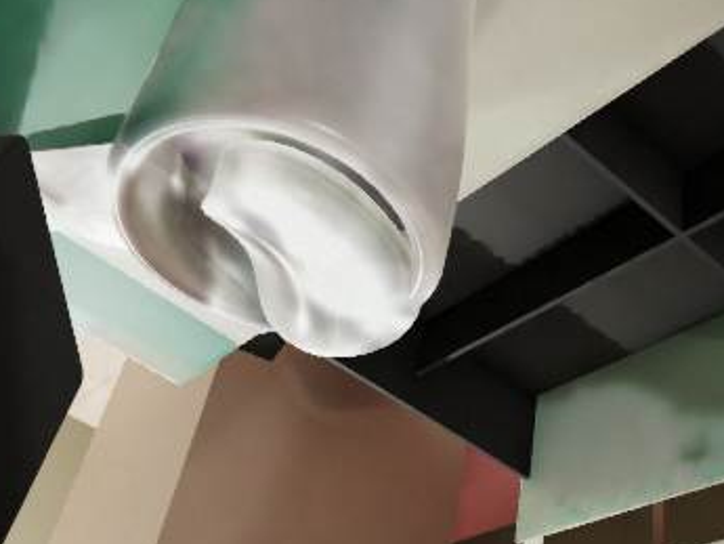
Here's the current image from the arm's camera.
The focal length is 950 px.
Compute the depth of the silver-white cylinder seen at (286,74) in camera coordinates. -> 146 millimetres
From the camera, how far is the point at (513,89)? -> 262 millimetres
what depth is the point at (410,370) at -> 494 millimetres
